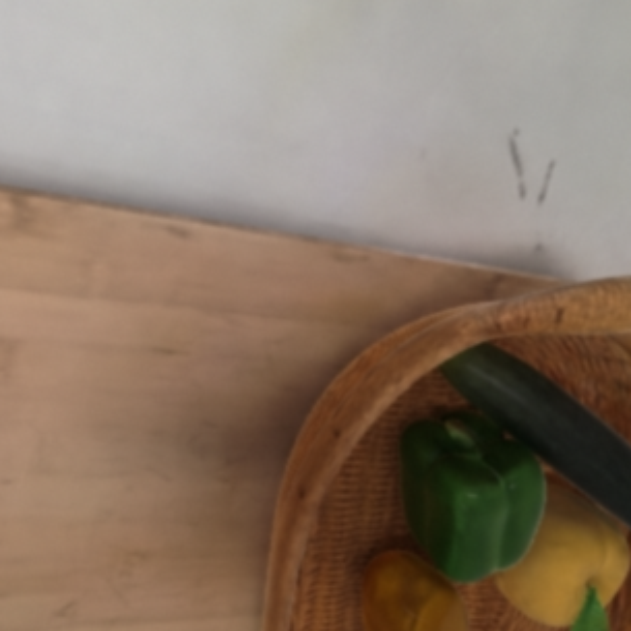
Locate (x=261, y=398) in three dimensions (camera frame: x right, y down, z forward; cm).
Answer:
(-3.1, 4.5, 35.8)

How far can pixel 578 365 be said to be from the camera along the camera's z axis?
1.388 ft

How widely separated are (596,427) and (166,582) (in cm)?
25.4

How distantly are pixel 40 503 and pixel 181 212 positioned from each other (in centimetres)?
16.7

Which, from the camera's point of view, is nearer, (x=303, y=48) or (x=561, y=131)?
(x=303, y=48)

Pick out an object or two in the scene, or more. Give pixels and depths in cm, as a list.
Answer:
- green bell pepper (489, 509): 34.8 cm
- dark green cucumber (536, 410): 35.7 cm

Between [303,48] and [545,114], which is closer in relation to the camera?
[303,48]

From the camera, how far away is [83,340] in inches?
11.93

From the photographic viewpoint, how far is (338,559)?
41.0 cm

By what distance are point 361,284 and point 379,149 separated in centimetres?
7.7

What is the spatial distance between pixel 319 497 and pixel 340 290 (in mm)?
112

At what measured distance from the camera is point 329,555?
1.339 ft

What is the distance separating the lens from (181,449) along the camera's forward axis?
1.143 feet

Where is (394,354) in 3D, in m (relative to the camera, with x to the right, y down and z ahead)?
(0.036, 0.017, 0.309)

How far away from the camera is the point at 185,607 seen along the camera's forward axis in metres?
0.388

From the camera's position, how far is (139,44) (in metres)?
0.281

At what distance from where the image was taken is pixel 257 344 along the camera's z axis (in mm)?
345

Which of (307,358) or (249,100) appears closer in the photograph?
(249,100)
